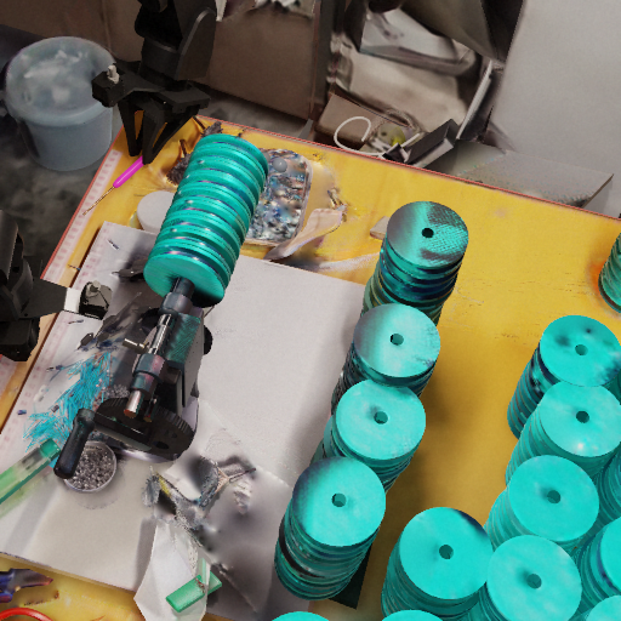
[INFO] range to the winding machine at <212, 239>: 86.4 centimetres
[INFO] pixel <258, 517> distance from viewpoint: 93.6 centimetres
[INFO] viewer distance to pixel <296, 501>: 78.8 centimetres
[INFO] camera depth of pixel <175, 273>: 86.8 centimetres
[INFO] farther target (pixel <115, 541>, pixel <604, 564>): pixel <115, 541>
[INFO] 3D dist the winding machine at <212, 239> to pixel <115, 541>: 29.6 centimetres
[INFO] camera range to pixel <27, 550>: 90.8 centimetres
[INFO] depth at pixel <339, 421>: 82.8 centimetres
